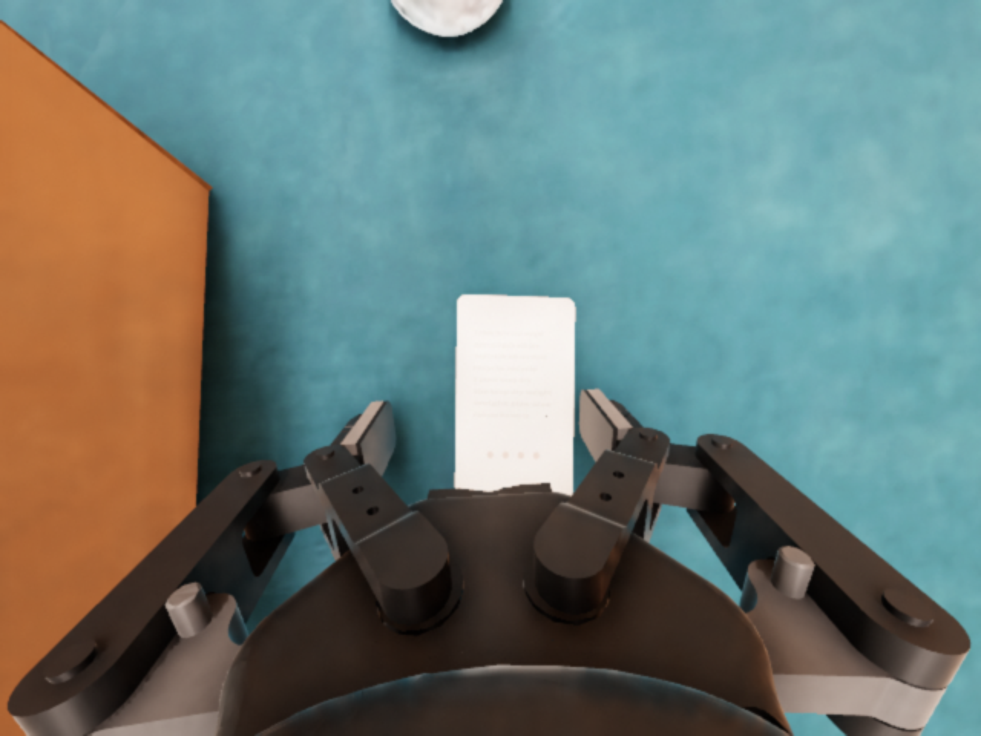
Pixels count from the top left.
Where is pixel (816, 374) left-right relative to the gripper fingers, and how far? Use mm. Centering the tool tip on pixel (816, 374) calls for a sideways translation of 161 mm to the right.
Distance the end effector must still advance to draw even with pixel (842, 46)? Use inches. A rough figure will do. The along-axis distance from the fingertips to pixel (842, 46) works out to 3 in.
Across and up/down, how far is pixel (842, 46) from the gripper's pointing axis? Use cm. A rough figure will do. Aligning the claw with pixel (842, 46) in the tool frame takes 18 cm to the right and 16 cm up.
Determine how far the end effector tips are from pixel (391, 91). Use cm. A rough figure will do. The separation between the fingertips and pixel (391, 91) measures 16 cm.
